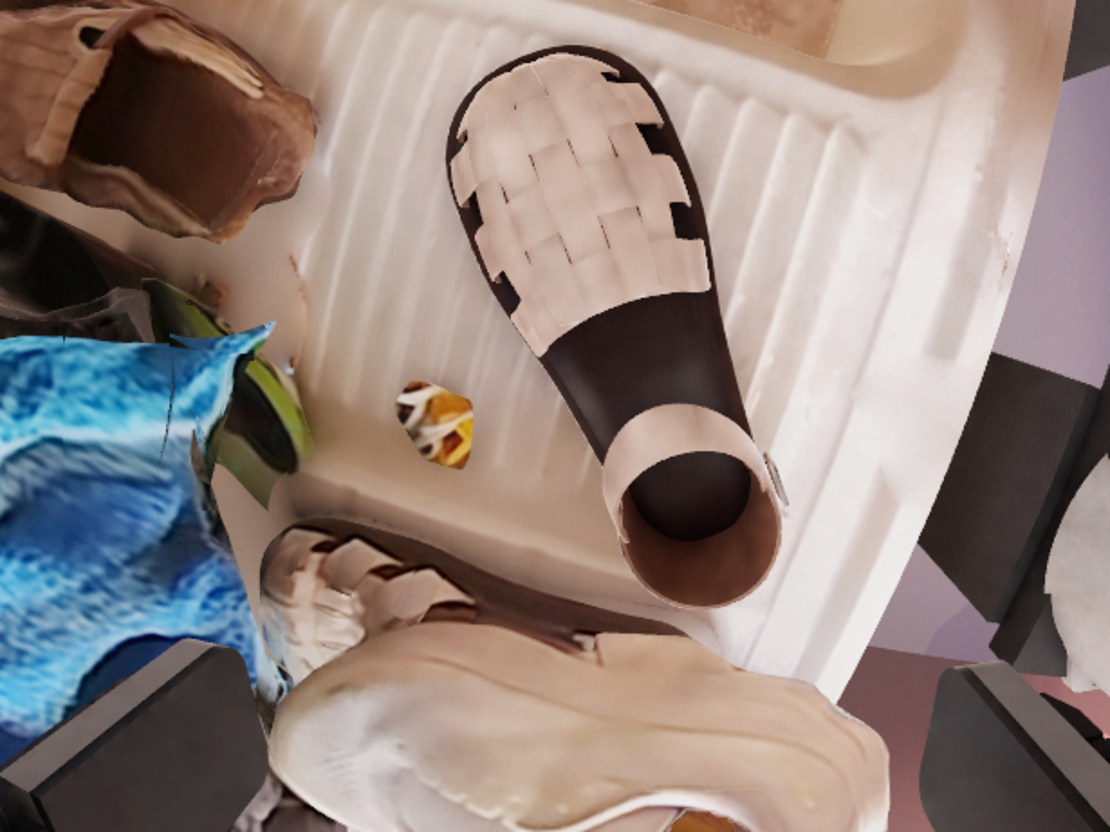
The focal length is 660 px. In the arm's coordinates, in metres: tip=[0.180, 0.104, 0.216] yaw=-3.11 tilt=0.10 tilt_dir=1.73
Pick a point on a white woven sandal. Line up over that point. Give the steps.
White woven sandal: at (540, 224)
Where the gripper would land: (622, 383)
Offset right in the picture ≈ -0.028 m
Offset up in the picture ≈ 0.065 m
Picture right, in the arm's axes = (cos(yaw), sin(yaw)) = (cos(-3.11), sin(-3.11)) = (-1.000, -0.032)
Picture up, in the arm's axes = (-sin(yaw), cos(yaw)) = (0.032, -1.000)
Move = offset right × picture right + offset up × picture up = -0.028 × (-1.000, -0.032) + 0.065 × (0.032, -1.000) = (0.030, -0.064) m
New position = tip + move = (0.180, 0.104) + (0.030, -0.064) = (0.210, 0.040) m
Distance to move = √(0.030² + (-0.064)²) = 0.071 m
Lined up to begin with (within 0.02 m)? 0.071 ≥ 0.02, so no
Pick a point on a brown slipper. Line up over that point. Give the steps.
Brown slipper: at (170, 154)
Where the gripper would land: (622, 383)
Offset right in the picture ≈ -0.194 m
Offset up in the picture ≈ 0.105 m
Picture right, in the arm's axes = (cos(yaw), sin(yaw)) = (cos(-3.11), sin(-3.11)) = (-1.000, -0.032)
Picture up, in the arm's axes = (-sin(yaw), cos(yaw)) = (0.032, -1.000)
Move = offset right × picture right + offset up × picture up = -0.194 × (-1.000, -0.032) + 0.105 × (0.032, -1.000) = (0.197, -0.099) m
New position = tip + move = (0.180, 0.104) + (0.197, -0.099) = (0.377, 0.005) m
Distance to move = √(0.197² + (-0.099)²) = 0.220 m
Lined up to begin with (within 0.02 m)? 0.220 ≥ 0.02, so no
